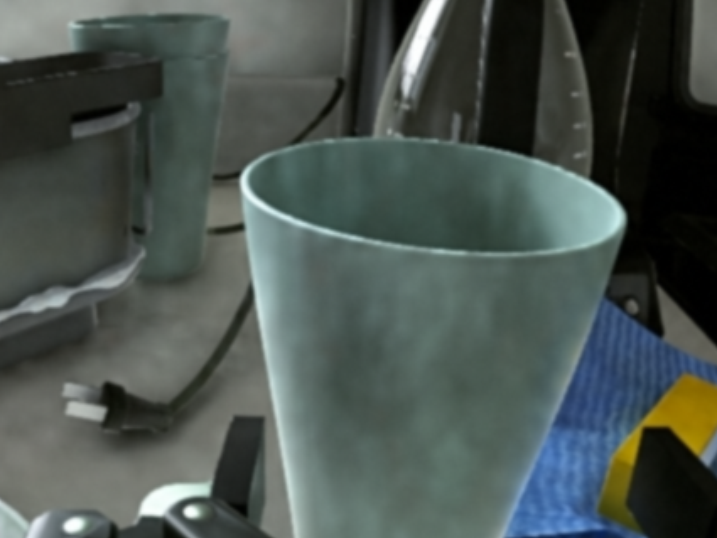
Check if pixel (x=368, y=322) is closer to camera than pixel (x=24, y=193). yes
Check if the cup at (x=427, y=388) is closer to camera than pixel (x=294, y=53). yes
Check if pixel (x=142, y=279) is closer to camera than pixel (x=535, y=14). no
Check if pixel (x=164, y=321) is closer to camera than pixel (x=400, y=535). no
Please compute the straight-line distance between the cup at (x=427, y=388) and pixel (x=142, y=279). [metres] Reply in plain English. 0.298 metres or so.
